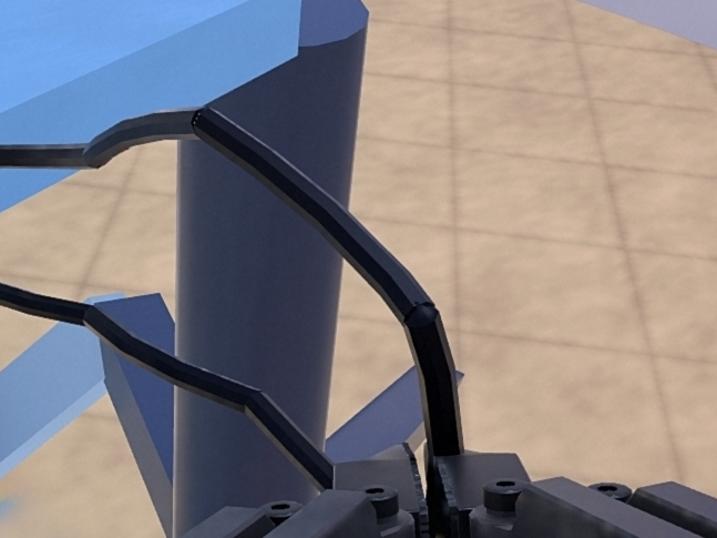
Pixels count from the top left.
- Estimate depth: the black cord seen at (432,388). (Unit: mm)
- 191 millimeters
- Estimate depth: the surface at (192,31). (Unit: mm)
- 507 millimeters
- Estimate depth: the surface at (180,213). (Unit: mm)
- 686 millimeters
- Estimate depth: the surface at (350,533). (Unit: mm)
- 148 millimeters
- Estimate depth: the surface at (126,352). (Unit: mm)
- 279 millimeters
